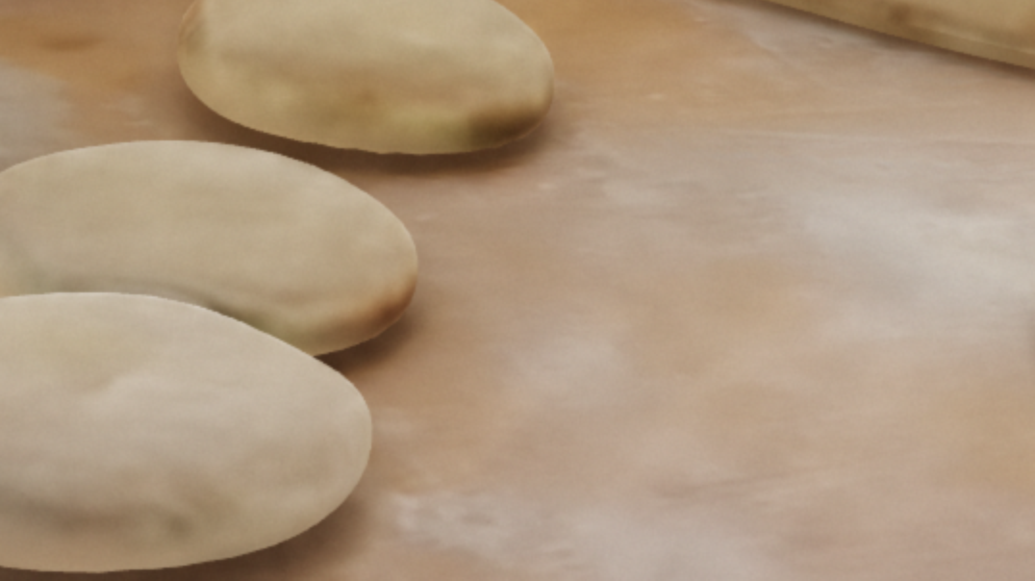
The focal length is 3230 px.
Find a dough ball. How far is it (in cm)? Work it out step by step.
Pixel: (285, 31)
Endpoints: (179, 30), (553, 79)
Apparent span = √((553 - 179)² + (79 - 30)²) = 377 px
Real span ≈ 5.7 cm
Depth = focal length × real span / apparent span = 3230 × 5.7 / 377 = 48.8 cm
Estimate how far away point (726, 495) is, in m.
0.37
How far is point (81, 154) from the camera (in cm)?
42.8
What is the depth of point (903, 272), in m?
0.45
